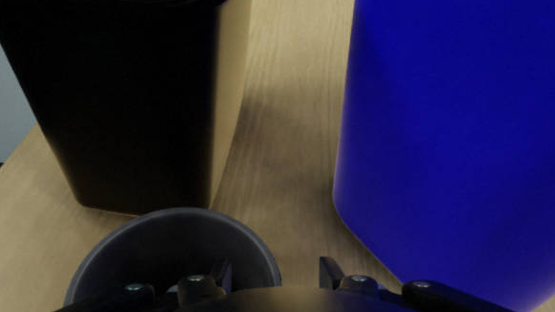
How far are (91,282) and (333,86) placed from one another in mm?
303

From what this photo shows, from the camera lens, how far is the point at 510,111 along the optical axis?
152 mm

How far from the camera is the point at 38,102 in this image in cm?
21.3

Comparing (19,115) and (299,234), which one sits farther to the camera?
(19,115)

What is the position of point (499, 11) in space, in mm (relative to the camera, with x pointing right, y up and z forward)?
(74, 48, 140)

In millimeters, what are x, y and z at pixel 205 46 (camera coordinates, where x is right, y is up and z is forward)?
(-34, 51, 194)

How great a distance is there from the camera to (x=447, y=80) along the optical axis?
0.168 m

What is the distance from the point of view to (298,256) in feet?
0.893

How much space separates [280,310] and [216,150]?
0.741ft

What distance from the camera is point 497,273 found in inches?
7.83

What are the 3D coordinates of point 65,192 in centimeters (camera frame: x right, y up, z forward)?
(-15.1, -2.6, 29.3)

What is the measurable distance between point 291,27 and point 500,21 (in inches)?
15.09

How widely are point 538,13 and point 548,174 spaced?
0.189ft

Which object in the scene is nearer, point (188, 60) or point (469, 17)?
point (469, 17)

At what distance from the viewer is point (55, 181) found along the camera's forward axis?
0.300 metres

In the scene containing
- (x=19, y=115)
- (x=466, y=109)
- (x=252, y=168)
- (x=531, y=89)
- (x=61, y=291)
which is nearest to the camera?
(x=531, y=89)

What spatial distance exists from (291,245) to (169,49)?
0.154 m

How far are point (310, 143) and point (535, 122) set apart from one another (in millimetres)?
216

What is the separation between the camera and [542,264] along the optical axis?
18.5 centimetres

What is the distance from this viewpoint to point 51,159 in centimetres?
31.5

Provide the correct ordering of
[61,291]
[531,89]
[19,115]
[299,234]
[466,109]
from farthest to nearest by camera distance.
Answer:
1. [19,115]
2. [299,234]
3. [61,291]
4. [466,109]
5. [531,89]

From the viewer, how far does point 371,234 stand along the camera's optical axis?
0.263 m

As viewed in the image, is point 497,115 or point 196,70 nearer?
point 497,115
